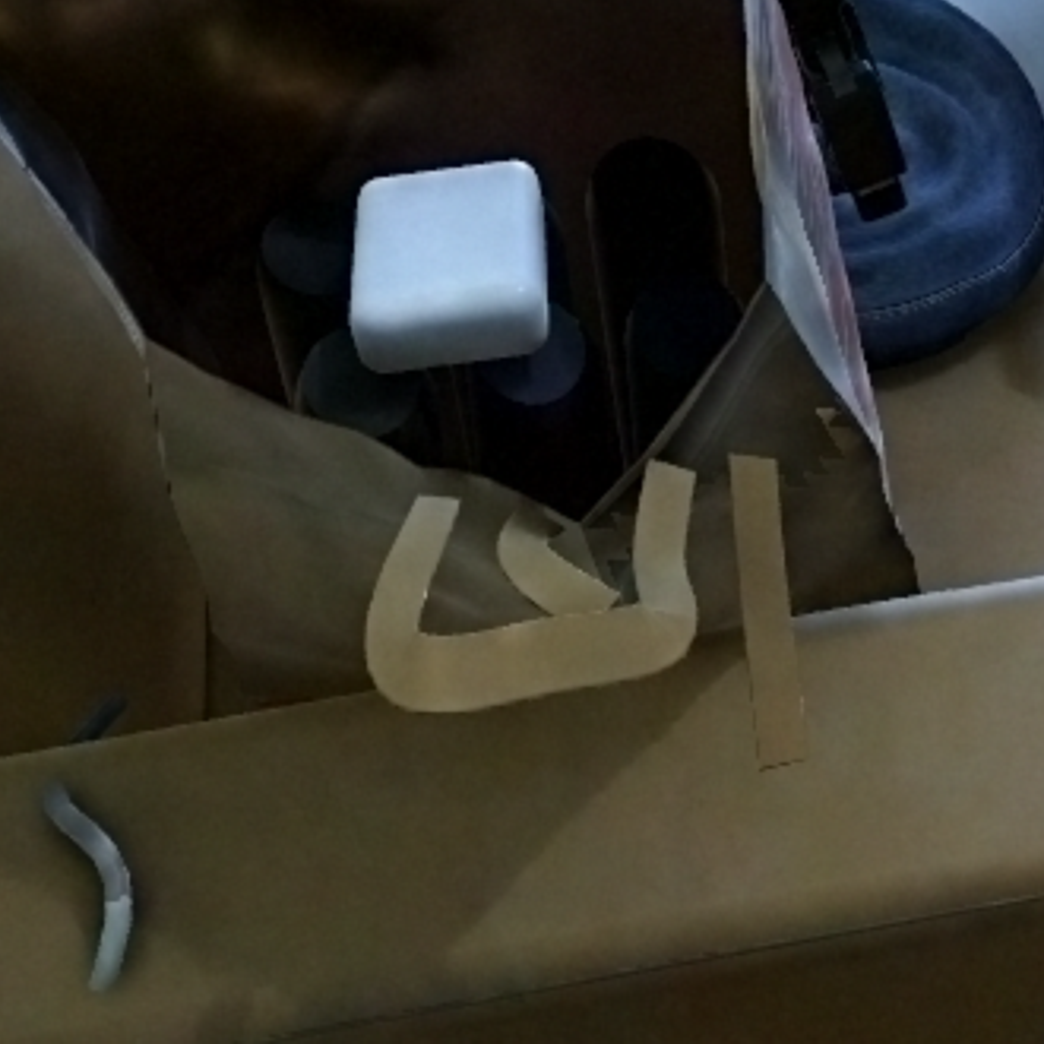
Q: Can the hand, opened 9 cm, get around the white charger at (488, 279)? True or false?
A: True.
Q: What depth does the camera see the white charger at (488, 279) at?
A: The white charger at (488, 279) sits about 64.4 cm away.
